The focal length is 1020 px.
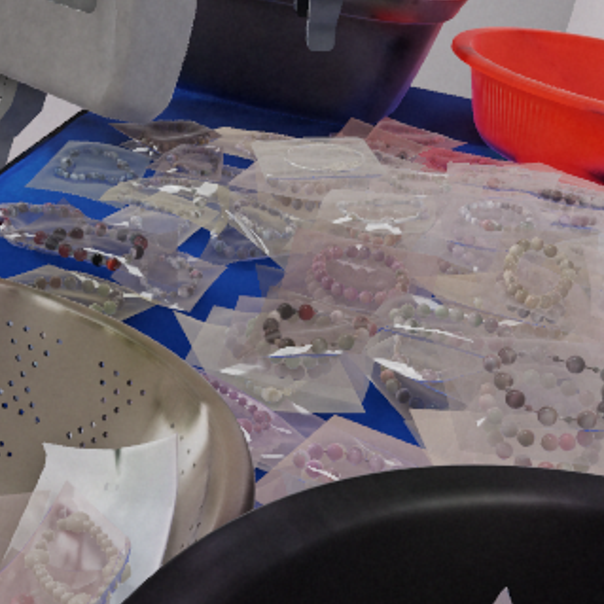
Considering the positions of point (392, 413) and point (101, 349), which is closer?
point (101, 349)

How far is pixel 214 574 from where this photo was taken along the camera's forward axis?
0.891 feet

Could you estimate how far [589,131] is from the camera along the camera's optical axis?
88.9 cm

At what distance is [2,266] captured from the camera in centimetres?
60.5

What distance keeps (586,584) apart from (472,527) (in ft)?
0.151

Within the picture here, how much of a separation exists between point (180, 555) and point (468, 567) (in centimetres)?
10.1

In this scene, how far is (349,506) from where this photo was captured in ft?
1.019

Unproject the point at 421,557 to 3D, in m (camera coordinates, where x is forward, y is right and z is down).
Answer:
(0.322, 0.036, 0.078)

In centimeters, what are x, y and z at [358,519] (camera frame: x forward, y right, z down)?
(30.6, 1.6, 6.4)

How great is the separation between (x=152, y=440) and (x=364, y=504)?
11.0 cm

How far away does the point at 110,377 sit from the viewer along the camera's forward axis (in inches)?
16.23

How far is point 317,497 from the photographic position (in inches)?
12.25

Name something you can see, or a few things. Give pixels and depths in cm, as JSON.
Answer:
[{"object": "heaped bagged bracelet", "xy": [192, 267], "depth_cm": 63.1}, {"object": "bagged dark bead bracelet", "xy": [529, 390], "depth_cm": 48.2}, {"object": "bagged bangle", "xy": [307, 167], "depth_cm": 72.7}]

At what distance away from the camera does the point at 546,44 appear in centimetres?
110.4

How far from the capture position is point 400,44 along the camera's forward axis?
925mm

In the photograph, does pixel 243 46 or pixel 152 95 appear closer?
pixel 152 95

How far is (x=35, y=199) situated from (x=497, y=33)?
0.570 metres
